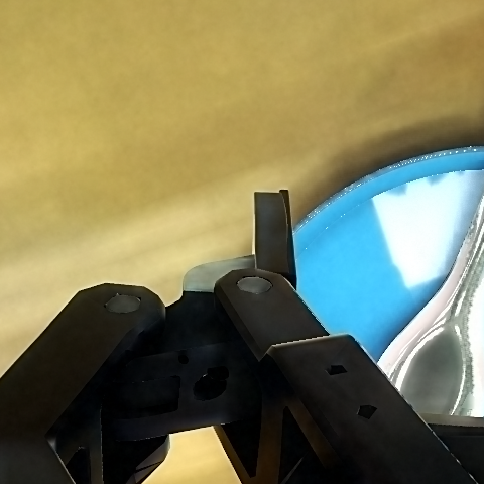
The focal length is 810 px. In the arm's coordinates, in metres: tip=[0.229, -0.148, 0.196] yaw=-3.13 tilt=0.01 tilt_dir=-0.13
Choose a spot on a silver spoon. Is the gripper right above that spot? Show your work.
Silver spoon: at (460, 381)
Where the gripper would land: (346, 83)
Offset right in the image ≈ 0.050 m
Offset up in the image ≈ -0.109 m
Image right, in the arm's axes = (cos(yaw), sin(yaw)) = (cos(-3.13), sin(-3.13)) = (-1.000, -0.012)
Image up, in the arm's axes = (-sin(yaw), cos(yaw)) = (0.012, -1.000)
Move = offset right * image right + offset up * image up = 0.050 * (-1.000, -0.012) + (-0.109) * (0.012, -1.000) = (-0.051, 0.108) m
Target = tip + move = (0.229, -0.148) + (-0.051, 0.108) = (0.178, -0.040) m
Distance to move = sqrt((-0.051)^2 + 0.108^2) = 0.119 m
Lined up (within 0.02 m)? 0.119 >= 0.02, so no
